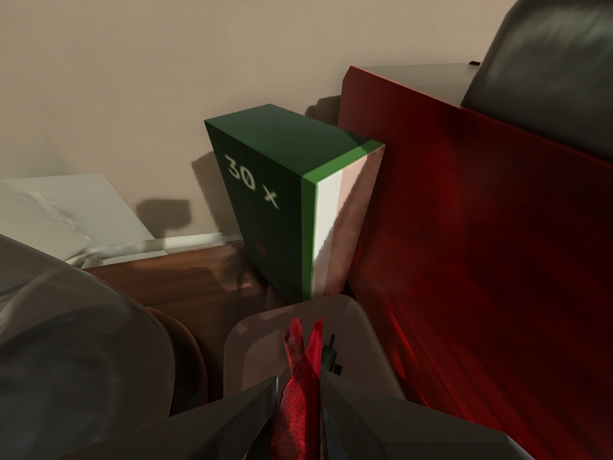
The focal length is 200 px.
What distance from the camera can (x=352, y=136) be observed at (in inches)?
4.42

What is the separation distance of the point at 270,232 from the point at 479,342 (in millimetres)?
123

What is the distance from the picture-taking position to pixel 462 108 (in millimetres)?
75

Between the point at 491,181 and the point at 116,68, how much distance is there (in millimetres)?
238

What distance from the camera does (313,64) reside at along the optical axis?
0.163 meters

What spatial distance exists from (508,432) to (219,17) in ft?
0.887

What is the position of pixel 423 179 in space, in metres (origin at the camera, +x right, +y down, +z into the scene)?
(0.056, -0.024, 0.097)

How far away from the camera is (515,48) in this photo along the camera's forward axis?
61mm

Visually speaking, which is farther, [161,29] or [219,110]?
[219,110]

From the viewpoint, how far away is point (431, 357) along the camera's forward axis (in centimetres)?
11.5

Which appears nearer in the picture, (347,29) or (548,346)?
(548,346)

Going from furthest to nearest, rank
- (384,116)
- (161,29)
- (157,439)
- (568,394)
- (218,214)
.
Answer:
(218,214), (161,29), (384,116), (568,394), (157,439)

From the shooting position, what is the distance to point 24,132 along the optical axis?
0.165m

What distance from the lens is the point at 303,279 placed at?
5.69 inches

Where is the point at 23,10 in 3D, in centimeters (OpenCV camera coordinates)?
(-17.2, -13.3, 12.2)

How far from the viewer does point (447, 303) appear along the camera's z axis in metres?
0.097

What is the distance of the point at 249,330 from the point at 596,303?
0.159 meters

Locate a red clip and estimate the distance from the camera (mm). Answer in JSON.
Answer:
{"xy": [291, 438], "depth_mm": 71}
